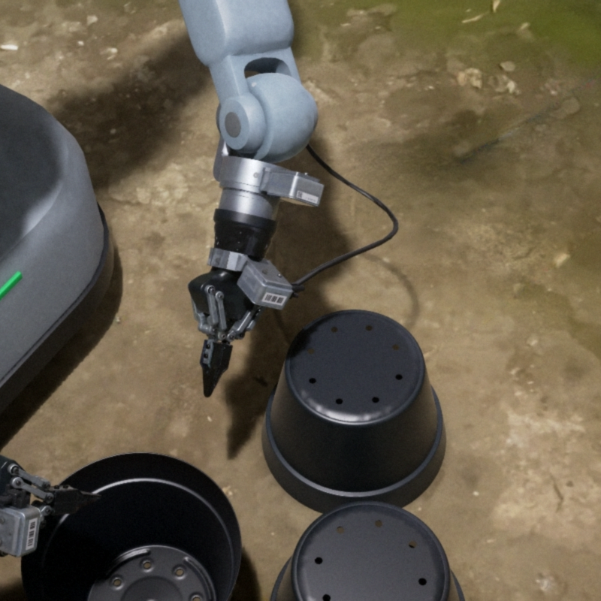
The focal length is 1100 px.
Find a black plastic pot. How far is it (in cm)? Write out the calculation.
Location: (385, 445)
Edge pixels: (264, 417), (440, 403)
Apparent size = sqrt((440 - 264)^2 + (417 - 403)^2) = 177 px
Physical size: about 20.6 cm
Depth = focal length * physical size / apparent size = 1100 * 20.6 / 177 = 128.0 cm
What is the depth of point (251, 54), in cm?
114.5
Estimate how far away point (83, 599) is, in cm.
123.5
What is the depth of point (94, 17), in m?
1.817
